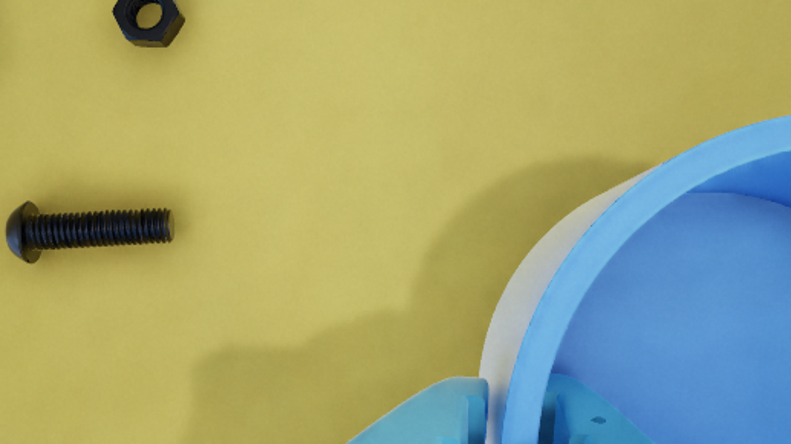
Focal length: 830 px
[request] What's the fingertip-to-target distance if the target is the black nut?
[reply] ~11.2 centimeters
[request] Tell me if the black bolt is further right than the fingers.
[reply] No
[request] If the gripper moves 4 centimeters in the direction it points, is it still short of the black bolt, or not?
[reply] Yes
